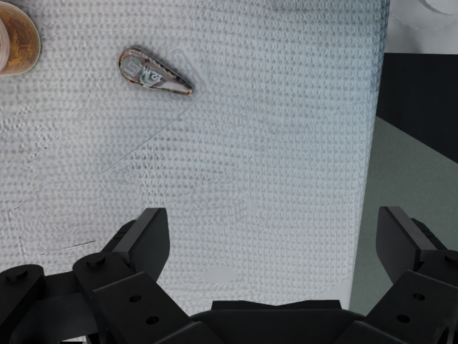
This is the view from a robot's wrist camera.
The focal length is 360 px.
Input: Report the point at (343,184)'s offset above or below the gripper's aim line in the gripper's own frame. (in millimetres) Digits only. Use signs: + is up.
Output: -90
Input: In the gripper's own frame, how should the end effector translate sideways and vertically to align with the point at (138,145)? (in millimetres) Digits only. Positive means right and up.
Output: [-160, -38]
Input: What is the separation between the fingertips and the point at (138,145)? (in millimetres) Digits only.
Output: 338
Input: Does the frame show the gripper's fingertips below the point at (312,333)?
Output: no
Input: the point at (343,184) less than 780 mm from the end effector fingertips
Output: yes
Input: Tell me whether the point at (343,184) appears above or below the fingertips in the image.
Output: above
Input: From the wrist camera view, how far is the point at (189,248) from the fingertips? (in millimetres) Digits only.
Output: 364
